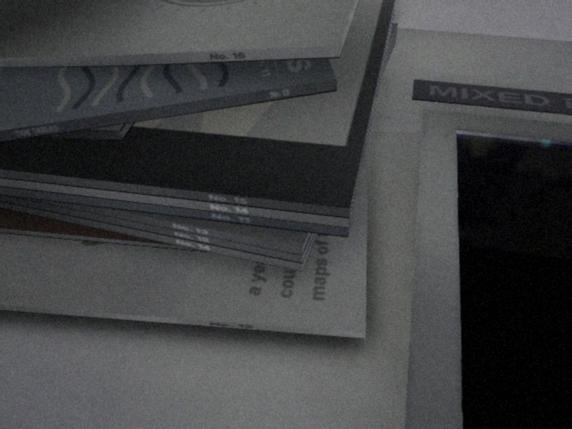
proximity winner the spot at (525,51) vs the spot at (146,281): the spot at (146,281)
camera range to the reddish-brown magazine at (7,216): 26.1 centimeters
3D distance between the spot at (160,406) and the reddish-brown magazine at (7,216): 11.7 centimeters
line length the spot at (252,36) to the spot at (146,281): 10.5 centimeters
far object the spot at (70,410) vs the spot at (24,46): the spot at (24,46)
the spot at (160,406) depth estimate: 20.4 centimeters
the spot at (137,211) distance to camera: 23.7 centimeters
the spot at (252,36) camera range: 23.3 centimeters
